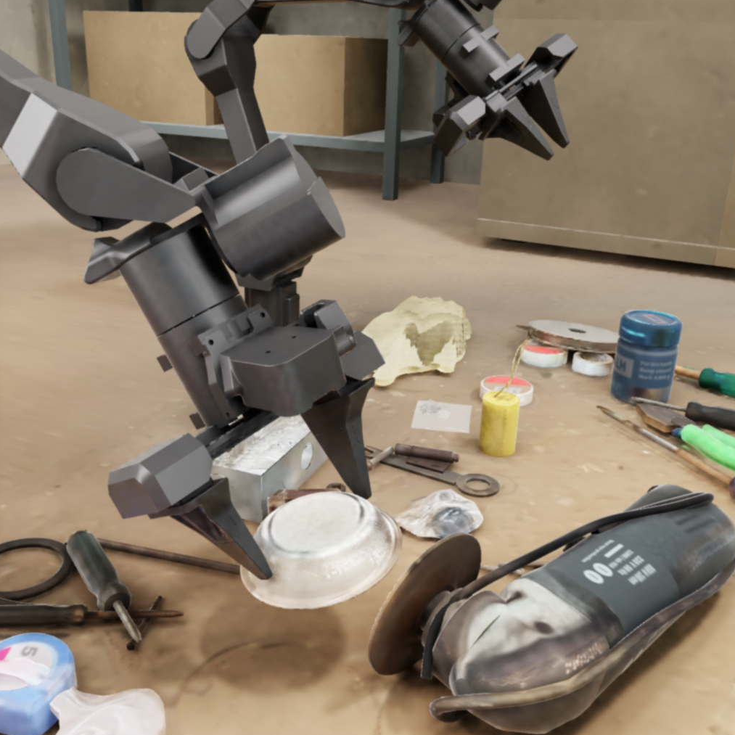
the yellow capacitor near (500,413) depth (from camera)	78.9 centimeters
depth at the black angle grinder near (501,671)	44.3 centimeters
viewer distance to the purple handled screwdriver near (680,453)	79.8 centimeters
nearest to cam (the pale yellow cloth near (418,328)|the surface at (679,166))	The pale yellow cloth near (418,328)
